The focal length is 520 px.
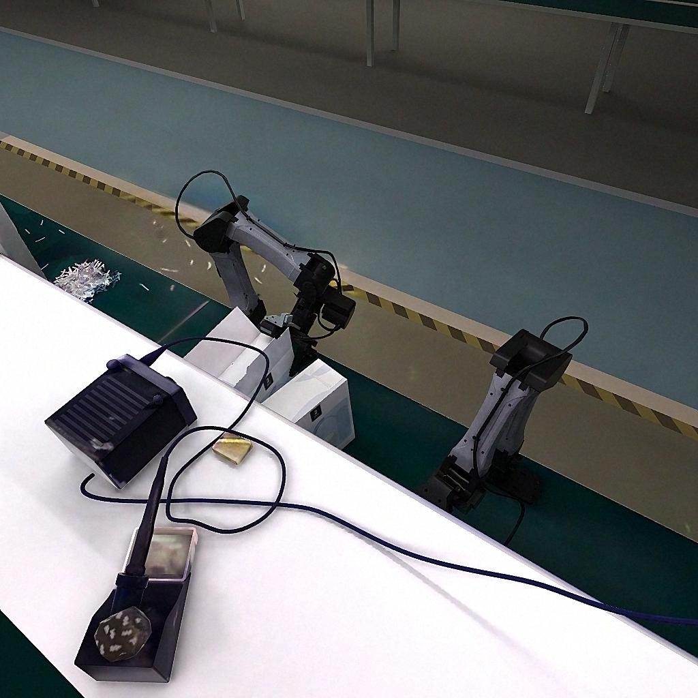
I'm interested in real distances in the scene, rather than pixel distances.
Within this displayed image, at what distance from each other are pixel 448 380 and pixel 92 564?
1.766 metres

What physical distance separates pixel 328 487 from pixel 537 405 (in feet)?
5.437

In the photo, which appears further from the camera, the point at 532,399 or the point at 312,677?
the point at 532,399

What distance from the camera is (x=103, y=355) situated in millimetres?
817

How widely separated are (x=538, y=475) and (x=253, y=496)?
72.5cm

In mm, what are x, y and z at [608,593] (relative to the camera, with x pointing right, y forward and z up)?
(490, 981, -461)

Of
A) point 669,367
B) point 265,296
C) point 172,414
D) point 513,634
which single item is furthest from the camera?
point 265,296

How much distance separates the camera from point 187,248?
9.495ft

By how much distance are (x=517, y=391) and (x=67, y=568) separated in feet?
2.149

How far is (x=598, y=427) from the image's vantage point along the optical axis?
202.7 cm

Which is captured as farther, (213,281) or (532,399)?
(213,281)

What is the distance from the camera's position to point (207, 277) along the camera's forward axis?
2.725 metres

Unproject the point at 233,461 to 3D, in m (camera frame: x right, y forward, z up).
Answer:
(-0.150, 0.674, -0.146)

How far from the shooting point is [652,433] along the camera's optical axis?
78.70 inches

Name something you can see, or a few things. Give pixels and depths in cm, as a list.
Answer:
- black soldering station [150, 414]: 64.5 cm
- yellow sponge [227, 449]: 68.2 cm
- black soldering iron stand [137, 645]: 48.5 cm
- long dark blue cable [607, 608]: 45.1 cm

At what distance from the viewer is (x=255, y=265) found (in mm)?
2771

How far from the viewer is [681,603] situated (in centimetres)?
96.4

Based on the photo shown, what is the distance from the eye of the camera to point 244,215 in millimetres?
1093
